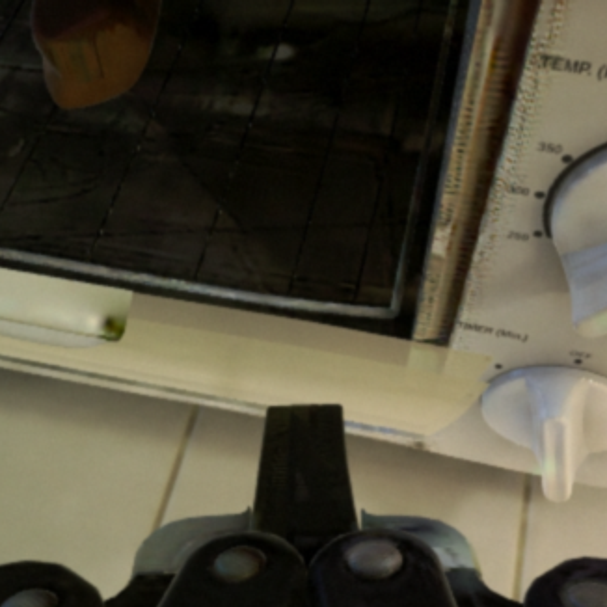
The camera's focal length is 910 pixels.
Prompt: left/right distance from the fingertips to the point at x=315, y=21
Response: Right 0.1 in

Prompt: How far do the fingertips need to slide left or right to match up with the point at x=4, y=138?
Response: Left 4.1 in

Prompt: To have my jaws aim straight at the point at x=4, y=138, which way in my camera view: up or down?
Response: Up

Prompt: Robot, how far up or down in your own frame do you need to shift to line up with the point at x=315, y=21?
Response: Up 2.4 in

